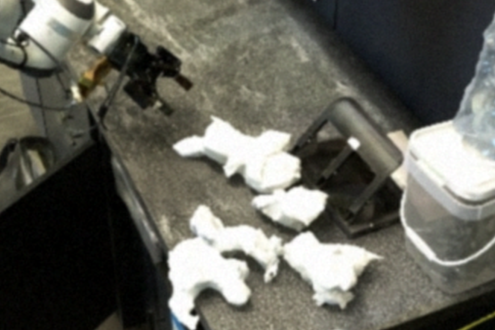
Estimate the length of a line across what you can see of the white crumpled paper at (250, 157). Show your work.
Actual size ≈ 26.4 cm
Opposite edges: (179, 141), (300, 169)
Size in pixels = sqrt((300 - 179)^2 + (169 - 141)^2) = 124 px
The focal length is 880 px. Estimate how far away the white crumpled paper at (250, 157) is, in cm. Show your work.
Distance from the camera = focal length * actual size / size in pixels = 880 * 26.4 / 124 = 187.4 cm
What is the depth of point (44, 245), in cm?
210.7
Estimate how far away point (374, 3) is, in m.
1.970
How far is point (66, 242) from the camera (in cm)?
217.7
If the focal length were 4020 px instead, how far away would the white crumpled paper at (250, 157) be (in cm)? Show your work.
Distance from the camera = focal length * actual size / size in pixels = 4020 * 26.4 / 124 = 855.9 cm
